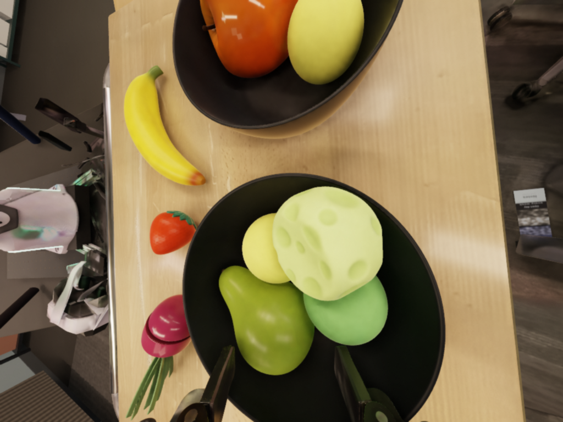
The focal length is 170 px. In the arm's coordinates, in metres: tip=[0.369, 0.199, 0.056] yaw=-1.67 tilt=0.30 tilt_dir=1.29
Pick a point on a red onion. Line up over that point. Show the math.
Red onion: pixel (156, 366)
Where the gripper would land: (295, 315)
Error right in the image ≈ -0.152 m
Error up in the image ≈ -0.068 m
Image right, in the arm's axes = (cos(yaw), sin(yaw)) = (cos(-1.67), sin(-1.67)) = (-0.099, -0.995)
Image up, in the arm's axes = (-sin(yaw), cos(yaw)) = (0.995, -0.099)
Move = error right × image right + error up × image up = -0.152 × (-0.099, -0.995) + (-0.068) × (0.995, -0.099) = (-0.053, 0.158) m
Goal = tip + move = (0.369, 0.199) + (-0.053, 0.158) = (0.316, 0.357) m
Length of the move = √((-0.053)² + 0.158²) = 0.167 m
Lined up to begin with (within 0.02 m)? 0.167 ≥ 0.02, so no
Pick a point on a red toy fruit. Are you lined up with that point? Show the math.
Red toy fruit: pixel (170, 225)
Where the gripper would land: (295, 315)
Error right in the image ≈ -0.126 m
Error up in the image ≈ 0.089 m
Image right, in the arm's axes = (cos(yaw), sin(yaw)) = (cos(-1.67), sin(-1.67)) = (-0.099, -0.995)
Image up, in the arm's axes = (-sin(yaw), cos(yaw)) = (0.995, -0.099)
Move = error right × image right + error up × image up = -0.126 × (-0.099, -0.995) + 0.089 × (0.995, -0.099) = (0.101, 0.117) m
Goal = tip + move = (0.369, 0.199) + (0.101, 0.117) = (0.470, 0.316) m
Length of the move = √(0.101² + 0.117²) = 0.155 m
Lined up (within 0.02 m)? 0.155 ≥ 0.02, so no
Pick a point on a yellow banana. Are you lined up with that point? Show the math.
Yellow banana: pixel (149, 120)
Where the gripper would land: (295, 315)
Error right in the image ≈ -0.175 m
Error up in the image ≈ 0.213 m
Image right, in the arm's axes = (cos(yaw), sin(yaw)) = (cos(-1.67), sin(-1.67)) = (-0.099, -0.995)
Image up, in the arm's axes = (-sin(yaw), cos(yaw)) = (0.995, -0.099)
Move = error right × image right + error up × image up = -0.175 × (-0.099, -0.995) + 0.213 × (0.995, -0.099) = (0.229, 0.153) m
Goal = tip + move = (0.369, 0.199) + (0.229, 0.153) = (0.598, 0.352) m
Length of the move = √(0.229² + 0.153²) = 0.275 m
Lined up (within 0.02 m)? 0.275 ≥ 0.02, so no
